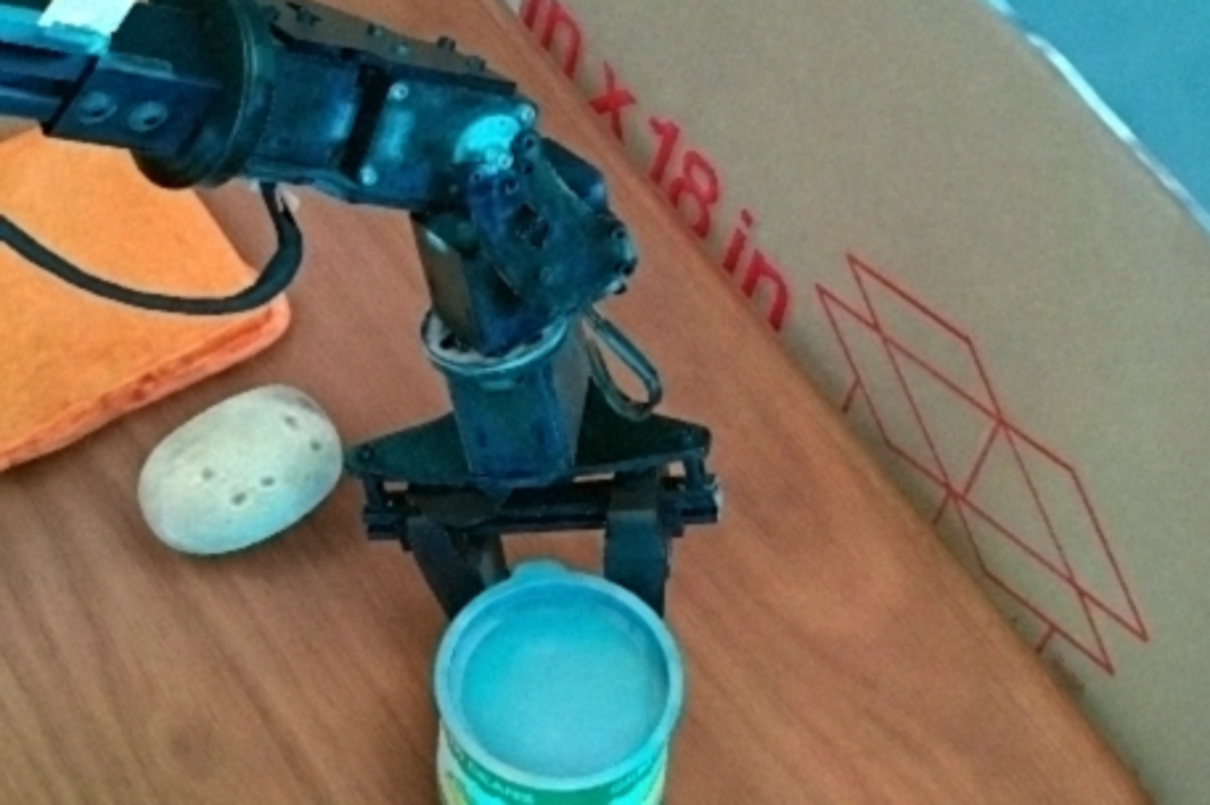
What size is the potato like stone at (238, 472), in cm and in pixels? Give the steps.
Actual span: about 5.9 cm
Edges: (145, 519), (333, 425)
Apparent span = sqrt((333 - 145)^2 + (519 - 425)^2) = 210 px
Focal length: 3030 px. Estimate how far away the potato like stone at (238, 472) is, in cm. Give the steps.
Depth = focal length * actual span / apparent span = 3030 * 5.9 / 210 = 85.1 cm
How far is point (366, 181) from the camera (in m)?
0.717
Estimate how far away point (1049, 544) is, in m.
0.866
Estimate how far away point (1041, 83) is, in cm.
80.5
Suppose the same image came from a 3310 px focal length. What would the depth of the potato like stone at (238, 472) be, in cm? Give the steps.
Depth = focal length * actual span / apparent span = 3310 * 5.9 / 210 = 93.0 cm
